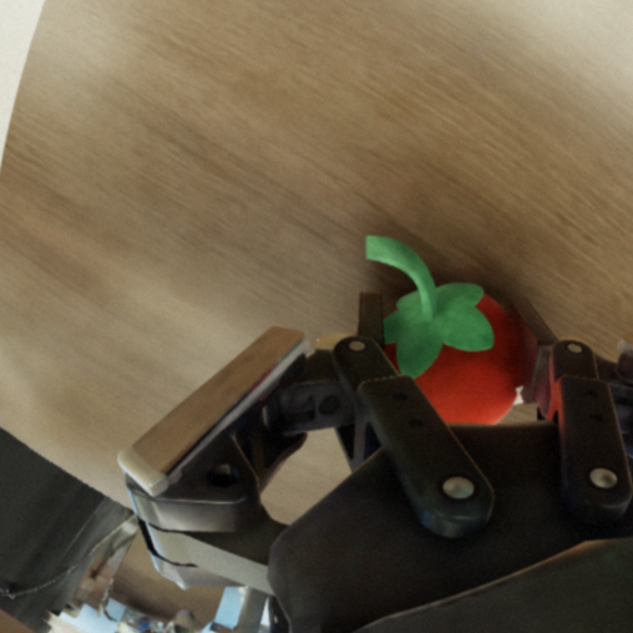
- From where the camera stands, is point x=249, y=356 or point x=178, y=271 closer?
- point x=249, y=356
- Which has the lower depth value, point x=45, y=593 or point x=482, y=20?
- point x=482, y=20
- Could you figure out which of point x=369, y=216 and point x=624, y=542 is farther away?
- point x=369, y=216
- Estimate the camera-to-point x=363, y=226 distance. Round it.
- 16 centimetres
